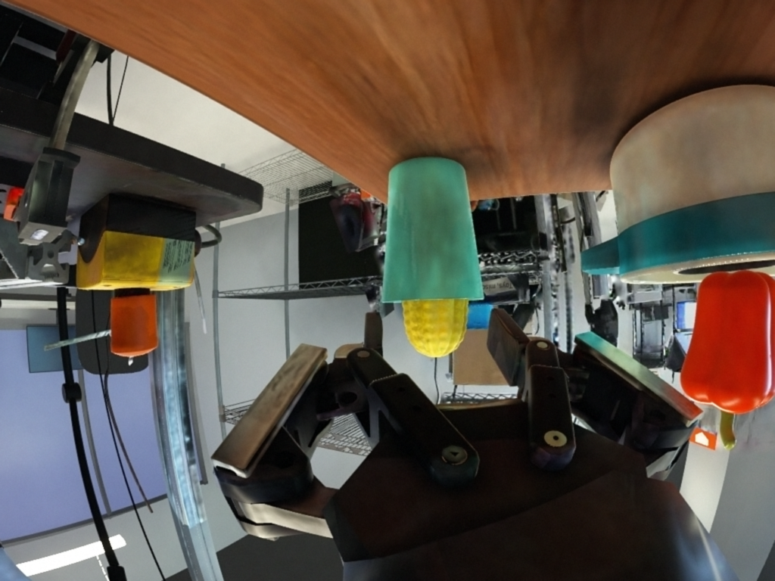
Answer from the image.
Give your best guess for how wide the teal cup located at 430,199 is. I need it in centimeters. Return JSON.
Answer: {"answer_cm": 4.0}
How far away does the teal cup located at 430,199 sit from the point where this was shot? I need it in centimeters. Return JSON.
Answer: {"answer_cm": 14.9}
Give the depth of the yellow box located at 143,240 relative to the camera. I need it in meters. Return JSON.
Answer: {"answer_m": 0.187}
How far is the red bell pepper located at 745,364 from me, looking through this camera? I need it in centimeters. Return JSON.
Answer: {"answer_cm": 7.8}
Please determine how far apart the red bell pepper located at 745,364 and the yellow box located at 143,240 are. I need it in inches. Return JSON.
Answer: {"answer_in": 12.4}
